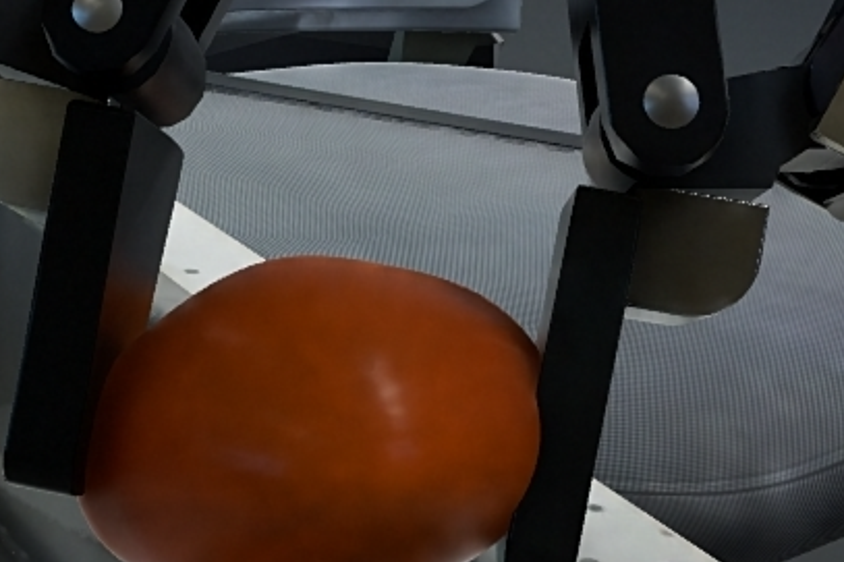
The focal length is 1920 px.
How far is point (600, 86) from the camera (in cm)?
17.9
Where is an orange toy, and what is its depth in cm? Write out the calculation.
Pixel: (264, 413)
Endpoints: (101, 390), (528, 483)
Size in pixels = sqrt((528 - 101)**2 + (483 - 390)**2) = 437 px
Physical size ~ 4.0 cm
Distance from the camera = focal length * physical size / size in pixels = 1920 * 4.0 / 437 = 17.6 cm
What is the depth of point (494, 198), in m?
0.834
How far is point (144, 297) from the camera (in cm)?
19.3
